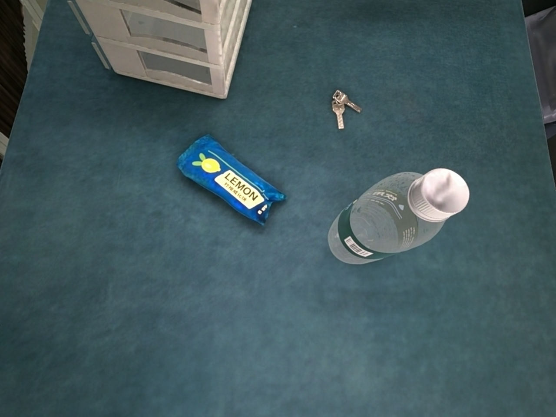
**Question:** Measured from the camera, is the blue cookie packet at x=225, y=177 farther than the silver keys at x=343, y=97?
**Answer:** No

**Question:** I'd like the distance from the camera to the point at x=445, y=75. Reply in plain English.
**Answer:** That's 22.3 inches.

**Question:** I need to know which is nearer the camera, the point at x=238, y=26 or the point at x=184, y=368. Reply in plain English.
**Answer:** The point at x=184, y=368.

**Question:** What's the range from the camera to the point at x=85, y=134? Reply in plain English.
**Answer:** 19.0 inches.

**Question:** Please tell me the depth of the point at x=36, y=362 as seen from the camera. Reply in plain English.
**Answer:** It's about 15.9 inches away.

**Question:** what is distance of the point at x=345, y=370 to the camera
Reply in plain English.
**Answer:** 17.0 inches or so.

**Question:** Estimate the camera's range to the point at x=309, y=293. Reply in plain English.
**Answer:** About 17.8 inches.

